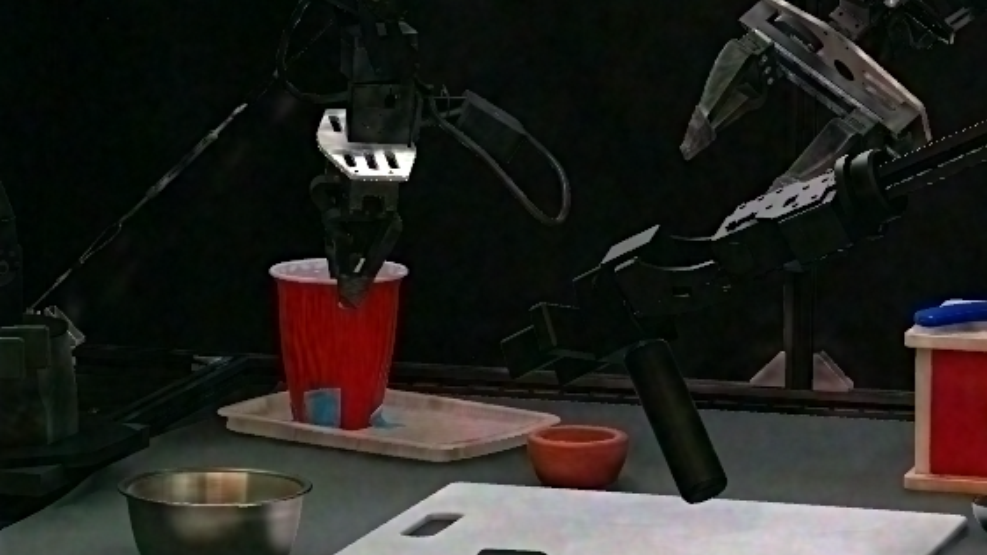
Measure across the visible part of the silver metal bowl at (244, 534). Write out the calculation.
Physical size ≈ 10.5 cm
Edge pixels: (129, 520), (298, 520)
Size in the image = 298 − 129 = 169 px
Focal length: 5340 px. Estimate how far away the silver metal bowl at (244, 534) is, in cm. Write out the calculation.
Depth = focal length × physical size ÷ size in the image = 5340 × 10.5 ÷ 169 = 331.8 cm
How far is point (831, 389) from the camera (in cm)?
391.4
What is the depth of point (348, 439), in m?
3.752
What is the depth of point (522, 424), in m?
3.833
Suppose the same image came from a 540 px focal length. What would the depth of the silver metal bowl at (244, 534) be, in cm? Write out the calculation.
Depth = focal length × physical size ÷ size in the image = 540 × 10.5 ÷ 169 = 33.6 cm
